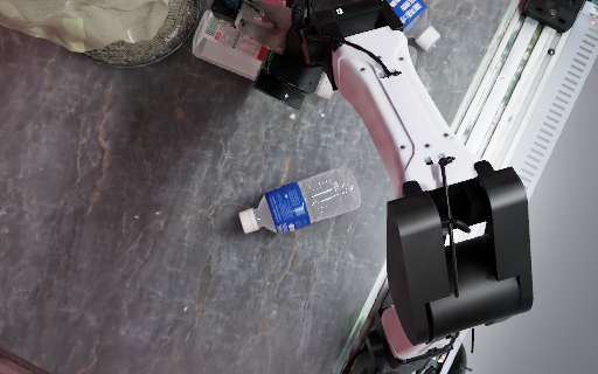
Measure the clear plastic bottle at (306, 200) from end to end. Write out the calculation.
Actual span ≈ 14.1 cm
Edge pixels: (255, 218), (357, 184)
Span in the image = √((357 - 255)² + (218 - 184)²) = 108 px
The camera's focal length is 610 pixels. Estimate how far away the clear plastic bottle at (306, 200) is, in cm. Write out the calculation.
Depth = focal length × actual span / span in the image = 610 × 14.1 / 108 = 79.6 cm
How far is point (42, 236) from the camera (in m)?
0.838
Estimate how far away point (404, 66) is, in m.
0.494
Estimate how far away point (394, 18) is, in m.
0.528
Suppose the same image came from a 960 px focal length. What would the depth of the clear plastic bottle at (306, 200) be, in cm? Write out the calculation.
Depth = focal length × actual span / span in the image = 960 × 14.1 / 108 = 125.3 cm
